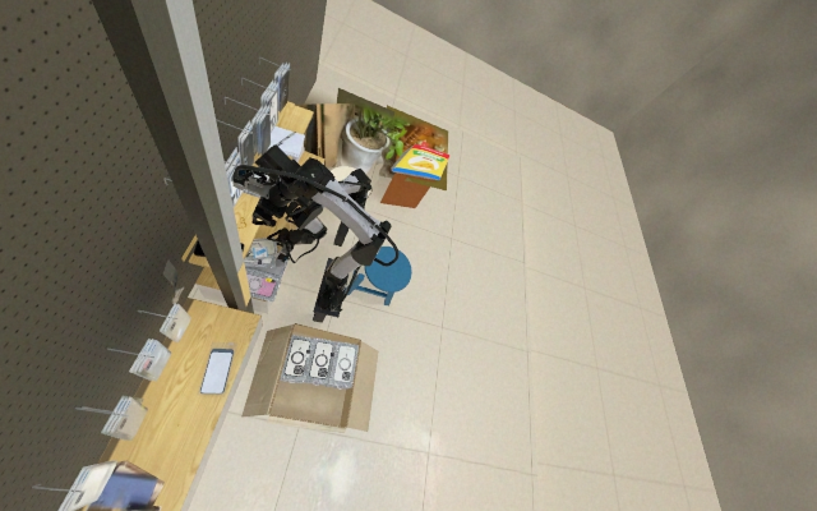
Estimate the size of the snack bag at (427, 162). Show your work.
Real size ≈ 29.3 cm
Opposite edges: (399, 157), (445, 166)
Size in pixels = √((445 − 399)² + (166 − 157)²) = 47 px
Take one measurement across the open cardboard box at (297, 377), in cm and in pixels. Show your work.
Real size ≈ 54.0 cm
Opposite edges: (256, 367), (372, 395)
Size in pixels = √((372 − 256)² + (395 − 367)²) = 119 px
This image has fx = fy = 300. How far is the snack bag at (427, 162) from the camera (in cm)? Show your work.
Depth = focal length × real size ÷ size in pixels = 300 × 29.3 ÷ 47 = 187.0 cm
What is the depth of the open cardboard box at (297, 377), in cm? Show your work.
Depth = focal length × real size ÷ size in pixels = 300 × 54.0 ÷ 119 = 136.1 cm
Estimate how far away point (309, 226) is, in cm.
125.6
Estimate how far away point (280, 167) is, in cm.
71.1
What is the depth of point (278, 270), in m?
1.393
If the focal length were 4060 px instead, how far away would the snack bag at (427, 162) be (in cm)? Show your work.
Depth = focal length × real size ÷ size in pixels = 4060 × 29.3 ÷ 47 = 2531.0 cm
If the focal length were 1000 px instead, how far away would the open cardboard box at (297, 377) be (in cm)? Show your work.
Depth = focal length × real size ÷ size in pixels = 1000 × 54.0 ÷ 119 = 453.8 cm
